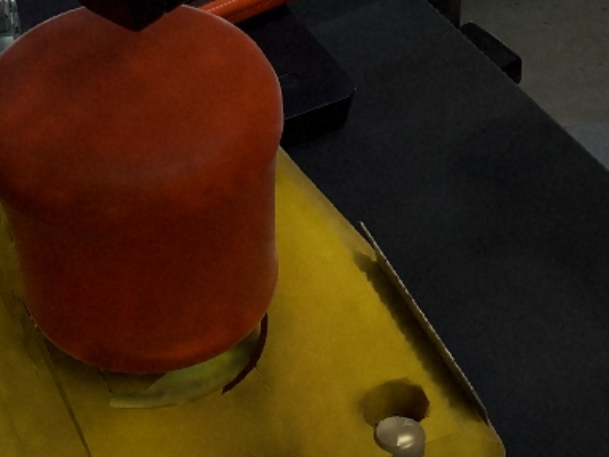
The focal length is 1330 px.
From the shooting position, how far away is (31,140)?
14.6 centimetres

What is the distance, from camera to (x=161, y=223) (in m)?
0.14

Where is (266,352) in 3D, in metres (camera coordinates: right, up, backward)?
(-0.005, -0.017, -0.181)

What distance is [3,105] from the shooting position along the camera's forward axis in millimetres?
151

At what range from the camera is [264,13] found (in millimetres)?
314

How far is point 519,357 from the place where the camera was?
0.833ft

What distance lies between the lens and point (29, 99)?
0.15 meters

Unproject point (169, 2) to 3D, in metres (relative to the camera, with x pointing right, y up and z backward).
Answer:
(-0.014, 0.024, -0.140)

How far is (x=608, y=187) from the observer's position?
28.6cm

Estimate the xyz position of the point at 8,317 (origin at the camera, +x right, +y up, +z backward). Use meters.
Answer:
(-0.041, -0.013, -0.183)

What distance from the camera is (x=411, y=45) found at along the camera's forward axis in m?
0.32

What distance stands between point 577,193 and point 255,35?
0.08 metres

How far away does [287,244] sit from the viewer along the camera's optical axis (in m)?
0.20
